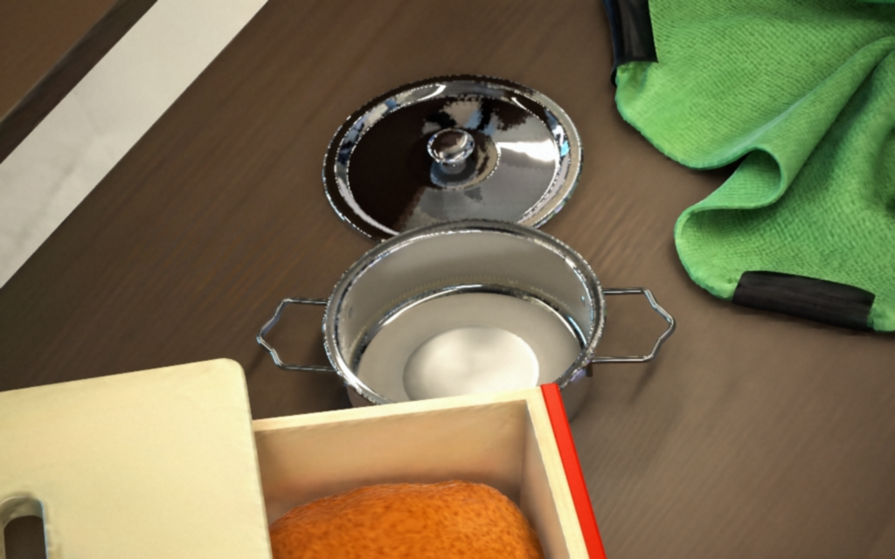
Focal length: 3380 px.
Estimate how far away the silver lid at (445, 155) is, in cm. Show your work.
Actual size ≈ 9.8 cm
Endpoints: (322, 167), (581, 143)
Size in pixels = √((581 - 322)² + (167 - 143)²) = 260 px
Distance from the camera = focal length × actual size / size in pixels = 3380 × 9.8 / 260 = 127.4 cm
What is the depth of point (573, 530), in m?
1.029
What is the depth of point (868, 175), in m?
1.230
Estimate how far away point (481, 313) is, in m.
1.221
